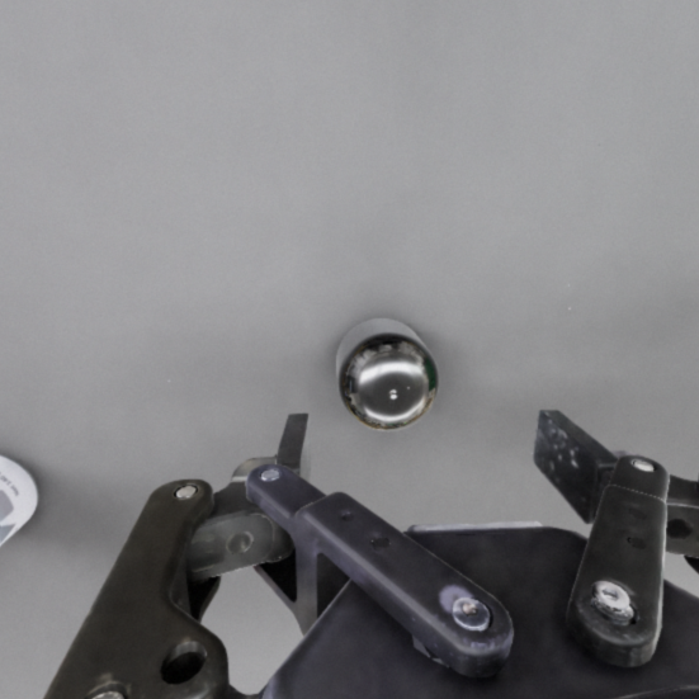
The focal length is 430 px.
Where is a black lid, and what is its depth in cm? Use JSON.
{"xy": [395, 360], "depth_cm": 20.1}
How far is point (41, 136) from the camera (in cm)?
21.1
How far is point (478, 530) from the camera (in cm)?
9.3
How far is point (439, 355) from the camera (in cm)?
25.5
